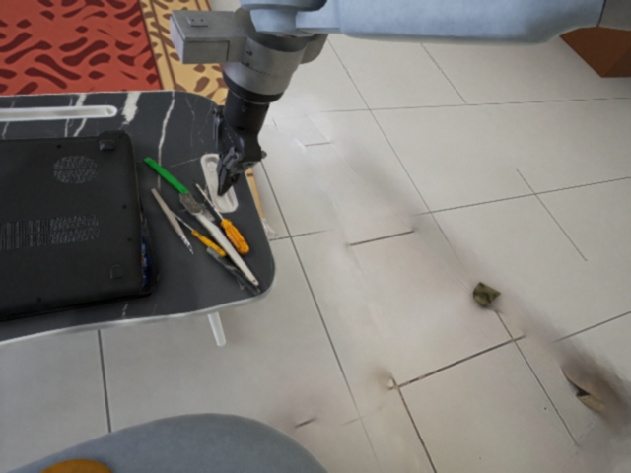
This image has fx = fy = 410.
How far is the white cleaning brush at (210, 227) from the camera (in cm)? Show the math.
Physical span ≈ 16.7 cm
Opposite edges: (182, 193), (258, 284)
Apparent span = √((258 - 182)² + (284 - 193)²) = 119 px
Distance from the camera = focal length · physical span / apparent span = 410 · 16.7 / 119 = 57.5 cm
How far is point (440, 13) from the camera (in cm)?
27.8
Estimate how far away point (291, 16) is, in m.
0.35
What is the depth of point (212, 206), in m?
0.57
